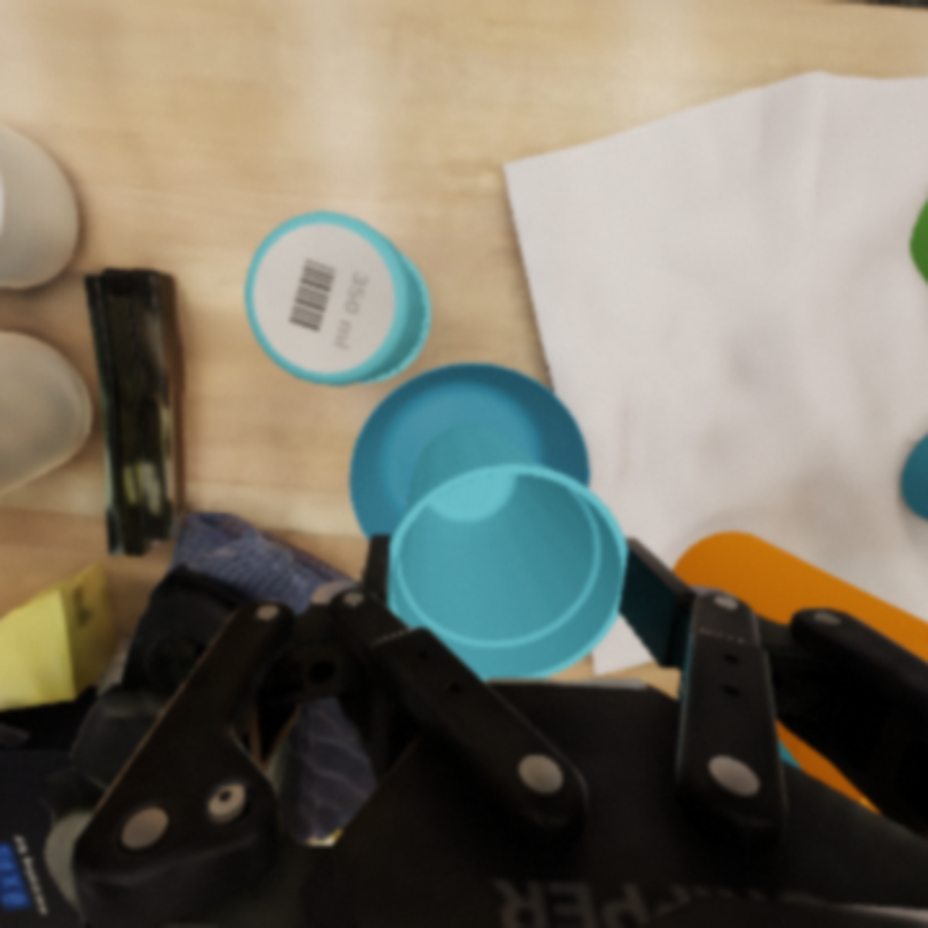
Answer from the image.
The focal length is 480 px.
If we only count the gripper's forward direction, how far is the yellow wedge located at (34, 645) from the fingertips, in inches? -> Approximately 3 in.
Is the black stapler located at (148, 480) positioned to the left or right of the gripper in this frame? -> Hmm, left.
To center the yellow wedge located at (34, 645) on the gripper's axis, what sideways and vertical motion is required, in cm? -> Go 25 cm to the left and 10 cm down.
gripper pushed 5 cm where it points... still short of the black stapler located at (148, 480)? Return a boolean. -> true
